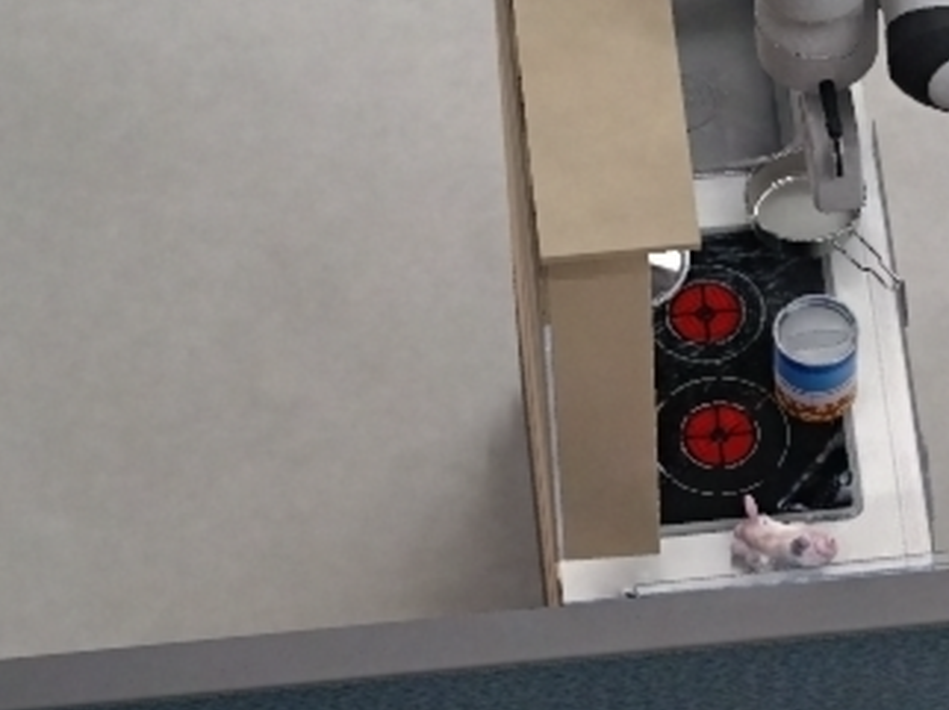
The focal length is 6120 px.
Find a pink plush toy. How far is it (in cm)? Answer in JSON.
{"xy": [788, 546], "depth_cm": 461.8}
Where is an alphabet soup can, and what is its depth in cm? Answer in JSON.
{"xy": [803, 343], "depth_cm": 466.5}
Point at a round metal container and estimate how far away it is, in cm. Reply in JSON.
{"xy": [773, 192], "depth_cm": 482.8}
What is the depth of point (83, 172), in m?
5.691
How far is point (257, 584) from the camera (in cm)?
543.9
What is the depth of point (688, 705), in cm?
438.8
